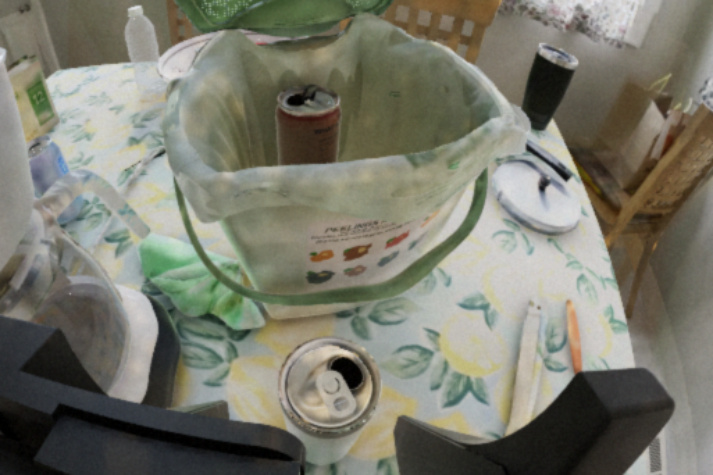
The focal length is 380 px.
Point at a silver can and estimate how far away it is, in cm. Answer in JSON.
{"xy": [317, 407], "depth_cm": 18.7}
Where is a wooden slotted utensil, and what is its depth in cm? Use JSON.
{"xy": [528, 349], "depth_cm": 36.1}
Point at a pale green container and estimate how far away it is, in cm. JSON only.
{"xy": [207, 131], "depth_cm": 24.8}
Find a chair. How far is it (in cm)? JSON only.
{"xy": [621, 215], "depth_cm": 98.2}
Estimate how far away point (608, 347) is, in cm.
37.1
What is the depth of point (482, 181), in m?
0.344
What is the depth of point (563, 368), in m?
0.357
